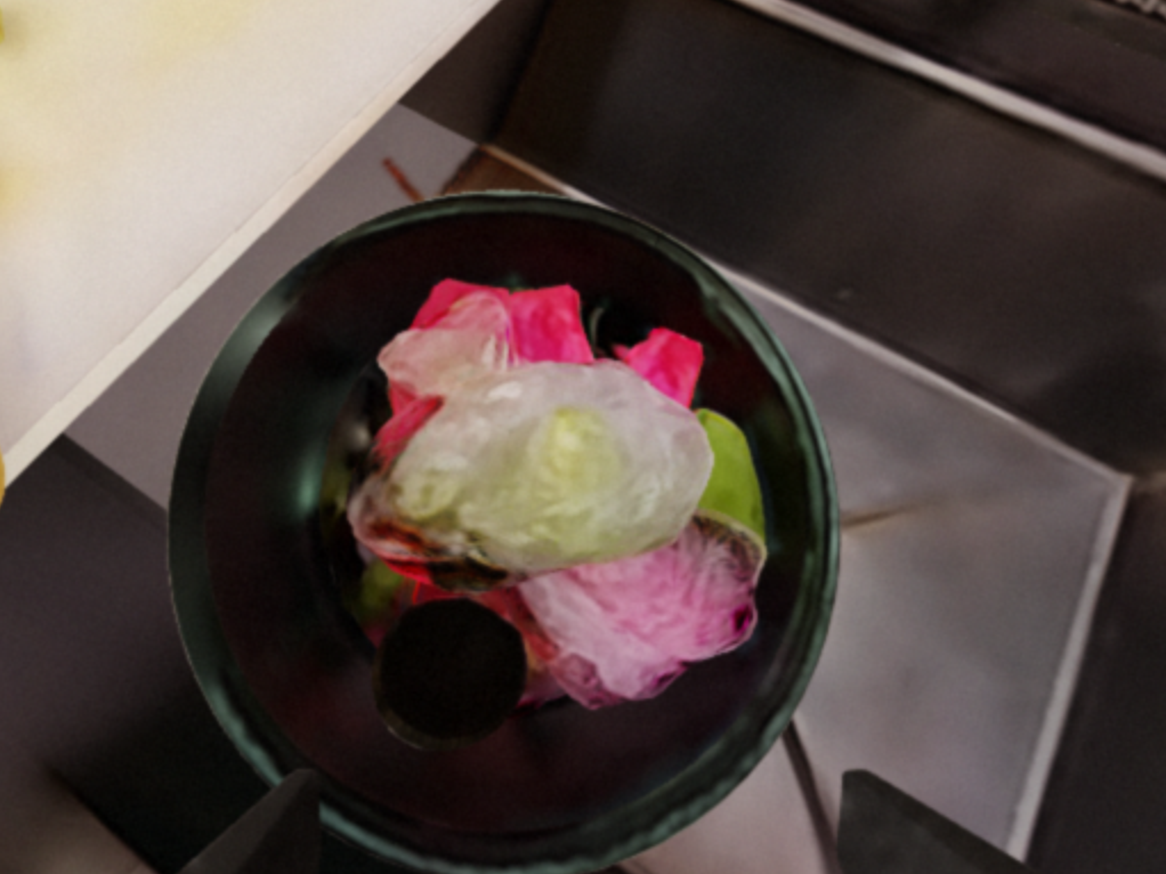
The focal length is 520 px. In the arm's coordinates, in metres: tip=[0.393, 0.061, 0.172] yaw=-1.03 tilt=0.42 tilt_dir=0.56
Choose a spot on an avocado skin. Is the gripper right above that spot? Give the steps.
Avocado skin: pixel (471, 662)
Where the gripper would land: (537, 630)
Error right in the image ≈ -0.028 m
Error up in the image ≈ -0.020 m
Image right, in the arm's axes = (cos(yaw), sin(yaw)) = (cos(-1.03), sin(-1.03)) = (0.515, -0.857)
Image up, in the arm's axes = (-sin(yaw), cos(yaw)) = (0.857, 0.515)
Move = error right × image right + error up × image up = -0.028 × (0.515, -0.857) + (-0.020) × (0.857, 0.515) = (-0.032, 0.014) m
New position = tip + move = (0.393, 0.061) + (-0.032, 0.014) = (0.361, 0.075) m
Distance to move = √((-0.032)² + 0.014²) = 0.035 m
Lined up (within 0.02 m)? 0.035 ≥ 0.02, so no
